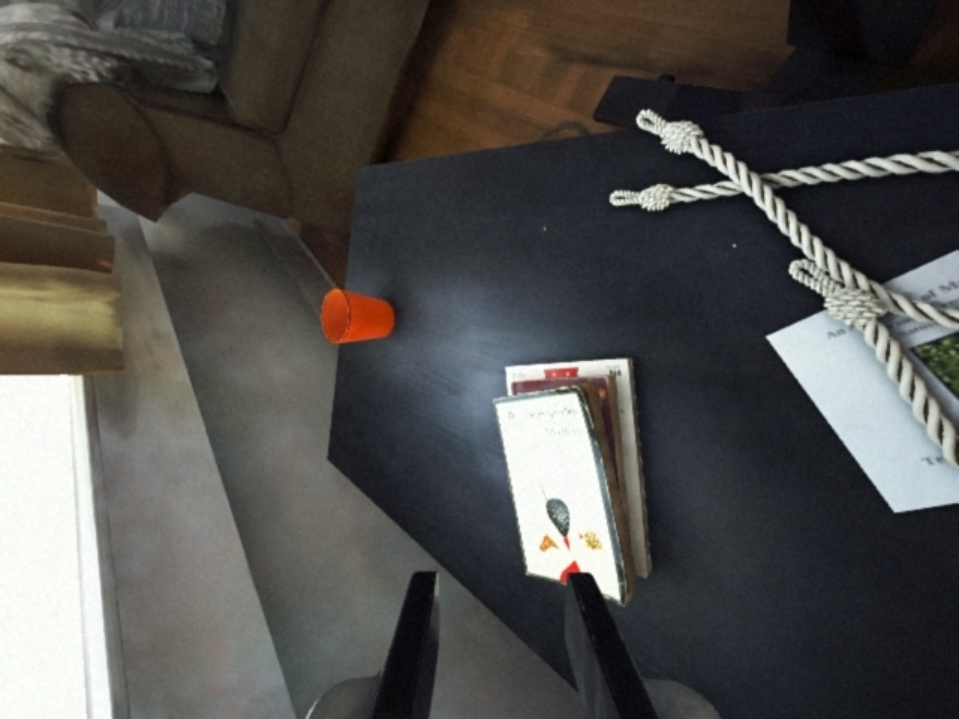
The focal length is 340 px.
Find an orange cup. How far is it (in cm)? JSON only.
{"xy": [339, 304], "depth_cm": 51.3}
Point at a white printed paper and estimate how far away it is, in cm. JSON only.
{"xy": [884, 429], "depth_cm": 21.3}
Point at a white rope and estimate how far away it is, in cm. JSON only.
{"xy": [848, 298], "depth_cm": 21.1}
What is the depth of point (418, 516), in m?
0.51
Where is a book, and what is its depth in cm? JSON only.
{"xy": [558, 445], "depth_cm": 31.0}
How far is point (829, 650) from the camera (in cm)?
23.5
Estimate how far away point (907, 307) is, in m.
0.20
